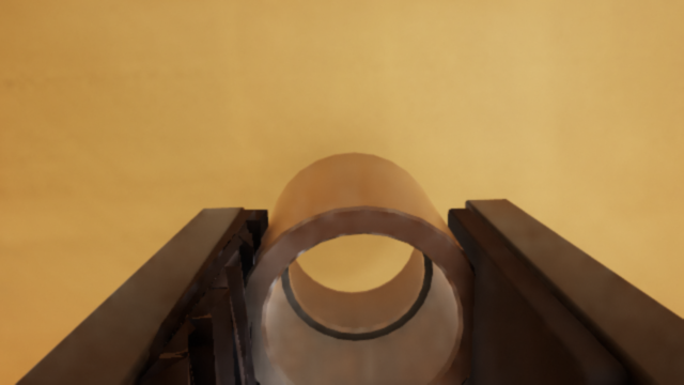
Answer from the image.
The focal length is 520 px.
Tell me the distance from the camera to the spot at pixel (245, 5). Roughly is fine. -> The depth is 4 inches.
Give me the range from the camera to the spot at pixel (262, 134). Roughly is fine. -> Maybe 4 inches.
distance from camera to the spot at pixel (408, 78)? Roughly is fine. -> 4 inches or so.
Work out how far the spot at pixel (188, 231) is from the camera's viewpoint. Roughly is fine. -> It's about 3 inches away.
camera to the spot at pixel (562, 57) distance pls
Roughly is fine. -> About 4 inches from the camera.
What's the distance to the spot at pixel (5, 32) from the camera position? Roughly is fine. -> About 4 inches from the camera.
